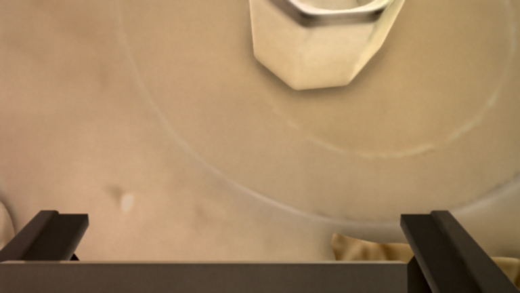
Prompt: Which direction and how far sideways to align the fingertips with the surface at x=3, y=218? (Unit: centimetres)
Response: 13 cm to the left

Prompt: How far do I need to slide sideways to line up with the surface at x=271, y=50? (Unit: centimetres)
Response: 1 cm to the right

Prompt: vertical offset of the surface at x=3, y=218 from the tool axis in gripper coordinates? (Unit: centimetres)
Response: 6 cm down

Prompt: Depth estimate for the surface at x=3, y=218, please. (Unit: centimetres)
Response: about 32 cm

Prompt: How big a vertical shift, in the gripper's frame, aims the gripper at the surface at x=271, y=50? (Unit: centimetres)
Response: 2 cm up

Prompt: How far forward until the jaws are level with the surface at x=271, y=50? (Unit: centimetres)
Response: about 15 cm

